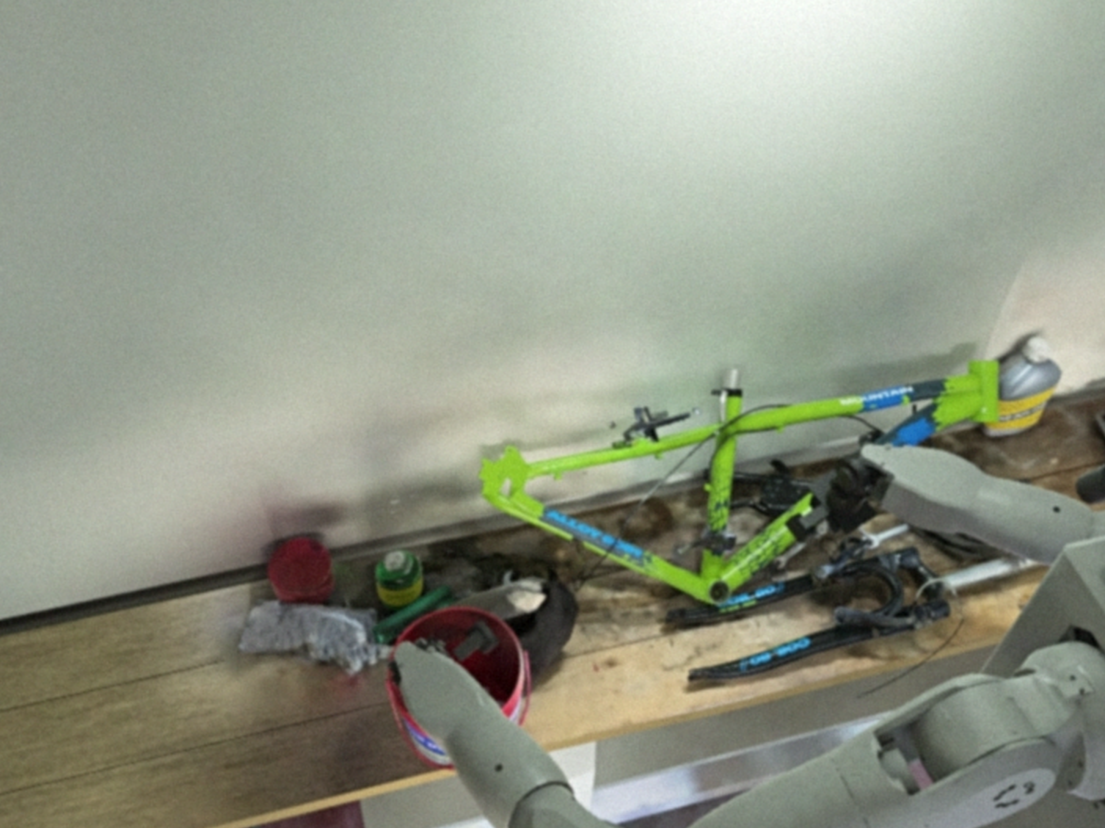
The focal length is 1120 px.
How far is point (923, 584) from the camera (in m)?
1.89
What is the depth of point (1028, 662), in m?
1.15
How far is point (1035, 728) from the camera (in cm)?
107.0
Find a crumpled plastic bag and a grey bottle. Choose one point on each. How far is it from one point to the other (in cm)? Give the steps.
Crumpled plastic bag: at (305, 624), depth ≈ 184.1 cm
Grey bottle: at (1024, 408), depth ≈ 209.2 cm
Difference in the image plane ≈ 135.3 cm
Depth difference = 209.2 - 184.1 = 25.1 cm
Straight-line distance = √(difference in the image plane² + depth difference²) = √(135.3² + 25.1²) = 137.6 cm
